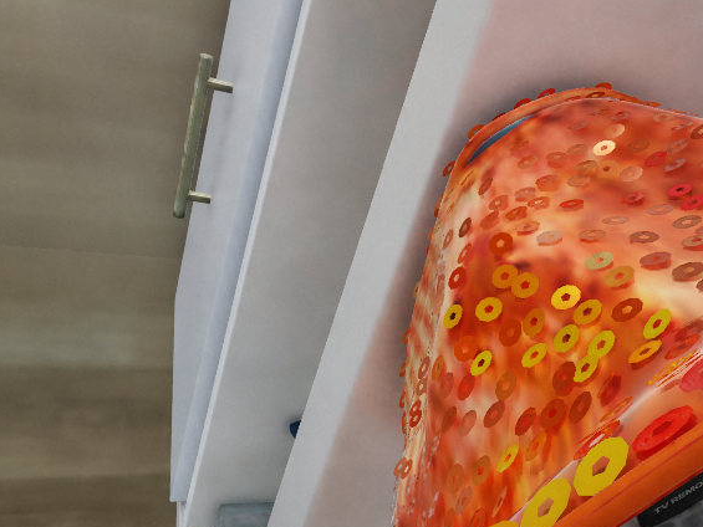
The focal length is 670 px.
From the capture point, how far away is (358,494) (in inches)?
9.04

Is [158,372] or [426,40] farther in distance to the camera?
[158,372]

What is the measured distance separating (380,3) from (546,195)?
0.245m

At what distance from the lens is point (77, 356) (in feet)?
3.055

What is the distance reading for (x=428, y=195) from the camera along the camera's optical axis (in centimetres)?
16.7

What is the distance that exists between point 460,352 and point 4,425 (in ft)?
3.321

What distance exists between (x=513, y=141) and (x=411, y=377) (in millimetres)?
71

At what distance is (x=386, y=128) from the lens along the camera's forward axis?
1.252 ft

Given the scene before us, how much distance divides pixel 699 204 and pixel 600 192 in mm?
22

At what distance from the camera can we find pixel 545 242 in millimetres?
111

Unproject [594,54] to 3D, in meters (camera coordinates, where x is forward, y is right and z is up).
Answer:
(0.154, 0.058, 0.050)

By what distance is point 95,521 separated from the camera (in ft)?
3.677

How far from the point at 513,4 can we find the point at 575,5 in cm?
1.5

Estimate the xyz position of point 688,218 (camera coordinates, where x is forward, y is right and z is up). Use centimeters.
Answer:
(10.4, 5.5, 0.7)

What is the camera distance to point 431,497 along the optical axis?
0.379ft

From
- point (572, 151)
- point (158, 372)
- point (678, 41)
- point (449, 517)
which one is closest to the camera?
point (449, 517)

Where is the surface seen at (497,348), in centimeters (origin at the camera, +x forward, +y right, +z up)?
(10.4, 2.3, -1.3)

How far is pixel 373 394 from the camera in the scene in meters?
0.204

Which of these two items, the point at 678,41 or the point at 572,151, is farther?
the point at 678,41

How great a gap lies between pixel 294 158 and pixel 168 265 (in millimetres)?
538

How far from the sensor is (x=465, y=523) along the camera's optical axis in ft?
0.326

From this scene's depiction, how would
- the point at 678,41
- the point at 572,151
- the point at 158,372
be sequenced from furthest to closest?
the point at 158,372 → the point at 678,41 → the point at 572,151
